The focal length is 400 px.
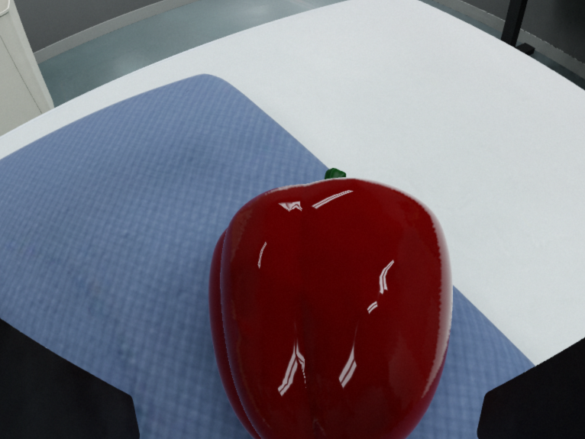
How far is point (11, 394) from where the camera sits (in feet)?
0.128

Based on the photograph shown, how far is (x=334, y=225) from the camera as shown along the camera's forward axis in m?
0.106

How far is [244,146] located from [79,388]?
0.196m

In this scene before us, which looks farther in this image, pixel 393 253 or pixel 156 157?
pixel 156 157

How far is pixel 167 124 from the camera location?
0.835 ft

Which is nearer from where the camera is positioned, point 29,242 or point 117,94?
point 29,242

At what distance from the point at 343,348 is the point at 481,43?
0.453 metres

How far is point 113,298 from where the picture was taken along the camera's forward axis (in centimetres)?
17.5

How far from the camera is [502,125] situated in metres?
0.315

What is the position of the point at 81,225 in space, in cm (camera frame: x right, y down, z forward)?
(-11.6, 0.5, 20.3)

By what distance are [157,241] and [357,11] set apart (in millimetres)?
421

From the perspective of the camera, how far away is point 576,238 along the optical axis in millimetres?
237

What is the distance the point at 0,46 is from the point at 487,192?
3.895ft

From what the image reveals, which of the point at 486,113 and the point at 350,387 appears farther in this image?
the point at 486,113

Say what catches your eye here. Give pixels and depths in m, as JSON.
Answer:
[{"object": "red pepper", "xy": [363, 291], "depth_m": 0.098}]

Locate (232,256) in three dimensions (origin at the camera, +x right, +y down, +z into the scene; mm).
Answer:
(-17, 11, 114)

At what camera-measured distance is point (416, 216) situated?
0.113m

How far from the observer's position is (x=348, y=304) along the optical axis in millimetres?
97
